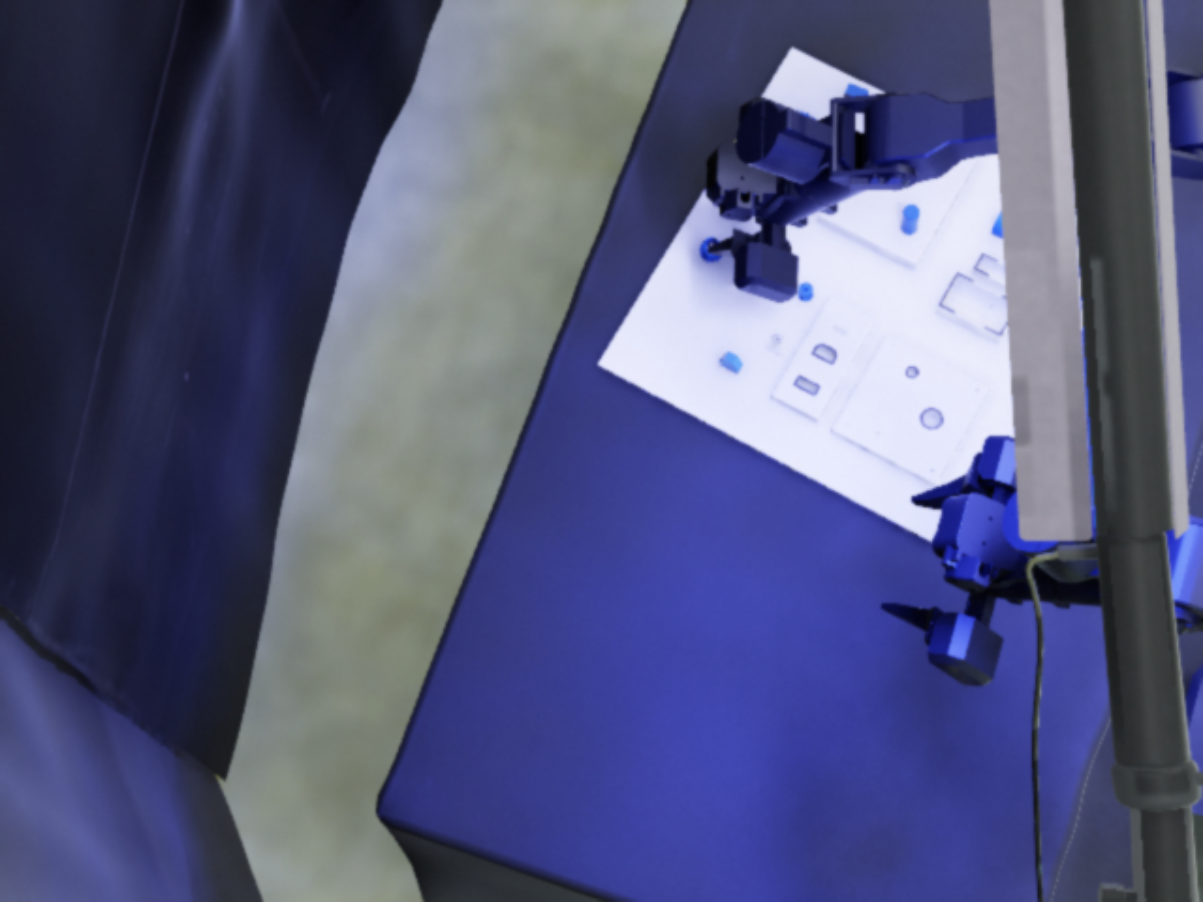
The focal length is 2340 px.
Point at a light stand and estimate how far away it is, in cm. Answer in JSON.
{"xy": [1059, 85], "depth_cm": 143.1}
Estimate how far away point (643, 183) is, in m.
2.289
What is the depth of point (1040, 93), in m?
1.437
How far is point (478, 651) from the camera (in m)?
2.153
